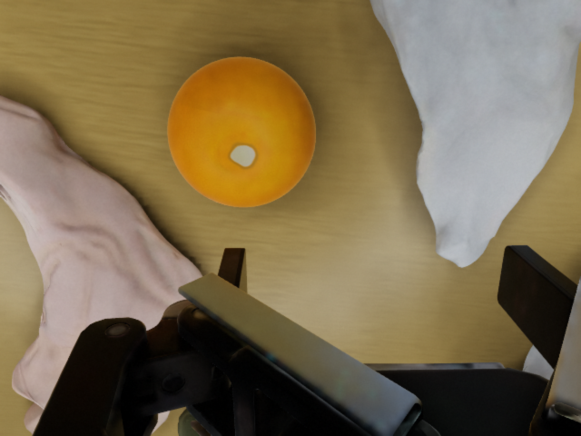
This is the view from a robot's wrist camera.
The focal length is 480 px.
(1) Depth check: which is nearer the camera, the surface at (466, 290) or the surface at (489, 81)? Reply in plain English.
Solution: Going with the surface at (489, 81).
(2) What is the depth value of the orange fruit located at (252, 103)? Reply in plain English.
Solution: Maybe 210 mm.
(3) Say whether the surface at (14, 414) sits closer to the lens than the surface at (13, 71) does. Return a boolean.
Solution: False
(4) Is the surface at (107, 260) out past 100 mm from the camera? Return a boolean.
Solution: True
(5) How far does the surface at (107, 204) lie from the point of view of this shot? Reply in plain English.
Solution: 274 mm or so.
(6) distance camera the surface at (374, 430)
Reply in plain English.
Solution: About 71 mm.
